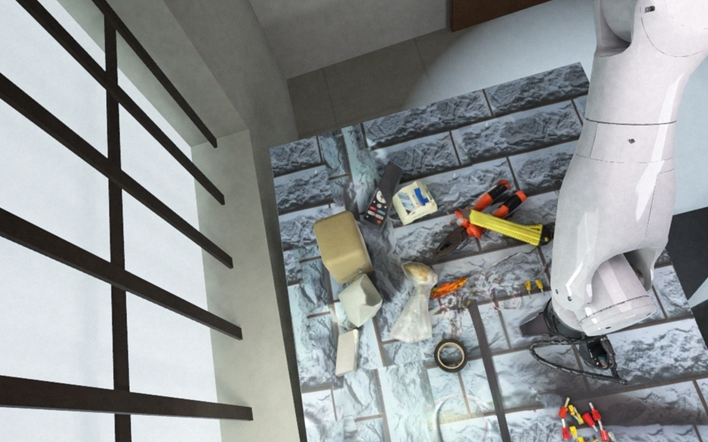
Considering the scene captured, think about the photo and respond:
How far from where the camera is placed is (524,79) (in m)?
1.084

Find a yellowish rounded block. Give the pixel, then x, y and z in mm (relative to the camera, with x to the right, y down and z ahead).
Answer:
[331, 236], at (-40, 28, 881)

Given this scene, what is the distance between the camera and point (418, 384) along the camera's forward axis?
2.918 ft

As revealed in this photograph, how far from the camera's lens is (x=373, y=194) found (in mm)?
1044

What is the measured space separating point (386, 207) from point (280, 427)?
1.538 ft

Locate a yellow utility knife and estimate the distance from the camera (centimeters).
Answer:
[533, 237], 93.8 centimeters

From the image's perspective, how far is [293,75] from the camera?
2194mm

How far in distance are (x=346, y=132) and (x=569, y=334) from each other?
0.613 meters

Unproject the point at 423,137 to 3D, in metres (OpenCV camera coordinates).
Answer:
(0.144, -0.173, 1.073)

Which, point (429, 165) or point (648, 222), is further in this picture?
point (429, 165)

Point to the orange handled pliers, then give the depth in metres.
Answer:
[452, 239], 0.954 metres

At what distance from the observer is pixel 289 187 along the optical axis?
108.5cm

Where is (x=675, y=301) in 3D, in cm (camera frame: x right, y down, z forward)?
(52.8, 13.3, 87.4)

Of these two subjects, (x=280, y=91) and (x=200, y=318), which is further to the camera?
(x=280, y=91)

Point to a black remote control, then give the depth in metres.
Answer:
[383,196], 1.007 metres

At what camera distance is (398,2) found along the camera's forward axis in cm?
197.1

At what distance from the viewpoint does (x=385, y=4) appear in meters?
1.965

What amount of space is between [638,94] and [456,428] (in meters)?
0.591

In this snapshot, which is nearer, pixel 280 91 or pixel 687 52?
pixel 687 52

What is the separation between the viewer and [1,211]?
1.541ft

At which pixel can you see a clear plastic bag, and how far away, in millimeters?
(409, 325), 918 millimeters

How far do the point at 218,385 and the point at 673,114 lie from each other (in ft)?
2.868
